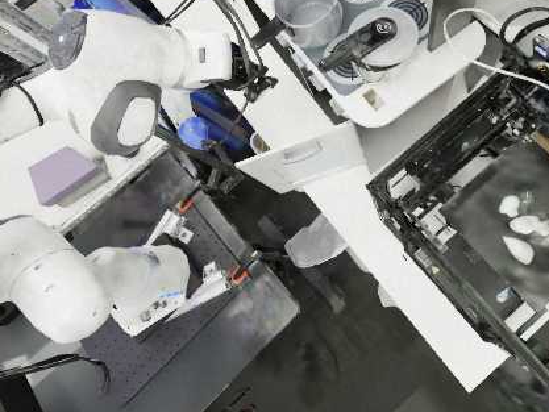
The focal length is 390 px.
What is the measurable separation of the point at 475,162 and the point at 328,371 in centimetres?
132.8

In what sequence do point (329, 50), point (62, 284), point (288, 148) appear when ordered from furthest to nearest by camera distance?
point (288, 148)
point (329, 50)
point (62, 284)

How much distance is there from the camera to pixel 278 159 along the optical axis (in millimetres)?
900

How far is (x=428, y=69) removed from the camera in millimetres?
665

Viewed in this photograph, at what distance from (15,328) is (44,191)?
57.3cm

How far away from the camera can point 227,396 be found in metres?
2.135

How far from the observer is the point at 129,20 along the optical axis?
463 mm

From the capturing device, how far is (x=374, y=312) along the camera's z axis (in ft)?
6.423

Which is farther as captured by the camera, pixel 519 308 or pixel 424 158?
pixel 519 308

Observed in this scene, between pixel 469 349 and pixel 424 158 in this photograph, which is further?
pixel 469 349

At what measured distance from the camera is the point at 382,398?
189.5 centimetres

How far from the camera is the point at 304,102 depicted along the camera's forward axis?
130.0cm

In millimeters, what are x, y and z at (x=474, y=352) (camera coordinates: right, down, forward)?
(543, 384, 1033)

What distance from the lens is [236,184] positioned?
230.6 centimetres

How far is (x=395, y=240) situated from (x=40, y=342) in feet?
3.359

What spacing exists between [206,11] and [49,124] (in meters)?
0.864

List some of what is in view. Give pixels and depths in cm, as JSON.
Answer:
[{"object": "lilac box", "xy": [45, 180], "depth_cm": 163.6}, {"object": "grey lid", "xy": [383, 26], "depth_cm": 62.4}, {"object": "grey pot", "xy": [313, 28], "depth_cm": 67.2}]

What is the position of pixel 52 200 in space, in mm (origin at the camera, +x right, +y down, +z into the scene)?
(-835, -41, 1631)
